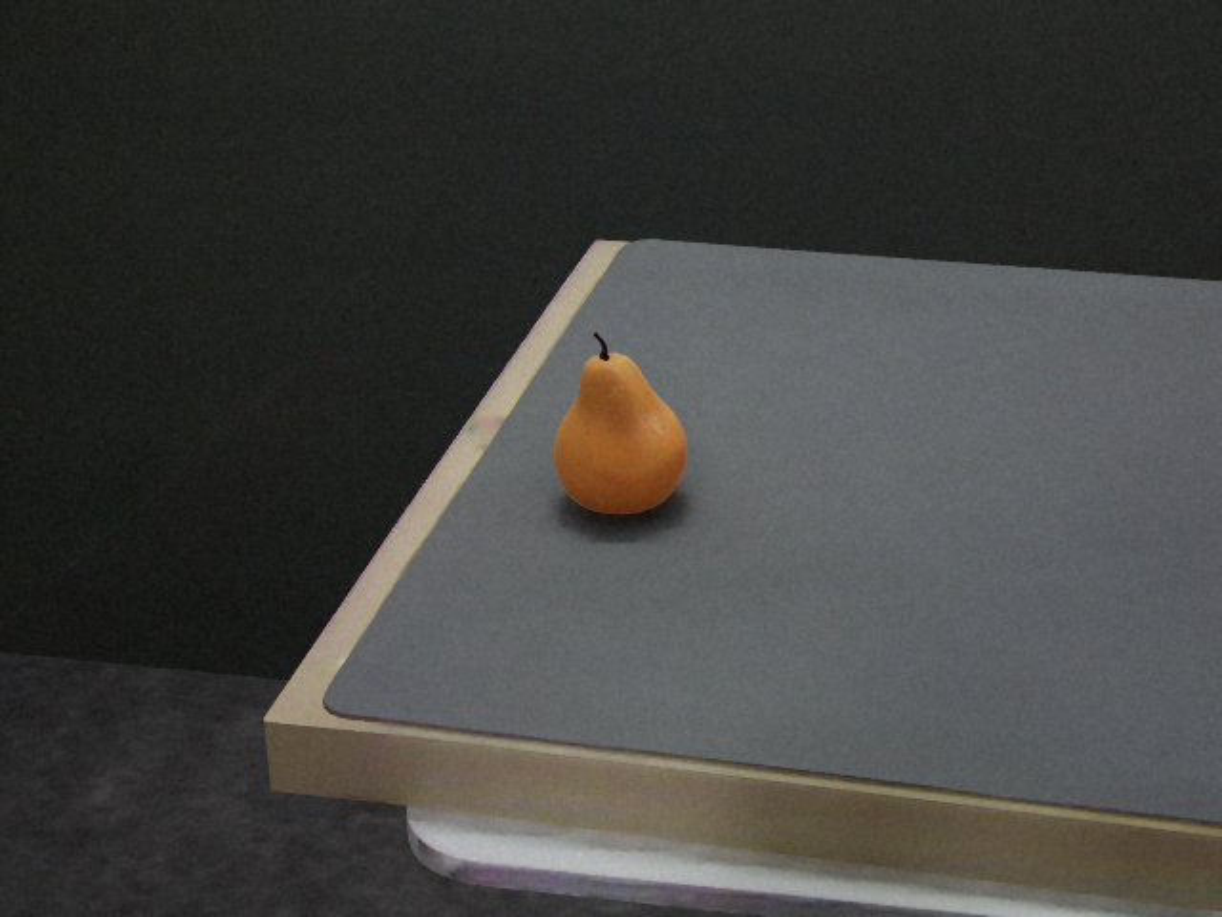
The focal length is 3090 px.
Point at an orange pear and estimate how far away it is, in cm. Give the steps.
Position in the image: (611, 453)
Edges: (597, 511), (647, 381)
Apparent size = sqrt((647 - 597)^2 + (511 - 381)^2) = 139 px
True size ≈ 7.6 cm
Depth = focal length * true size / apparent size = 3090 * 7.6 / 139 = 168.9 cm
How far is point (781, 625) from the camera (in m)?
1.57
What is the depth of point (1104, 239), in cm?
264.0
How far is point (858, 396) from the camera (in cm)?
180.8
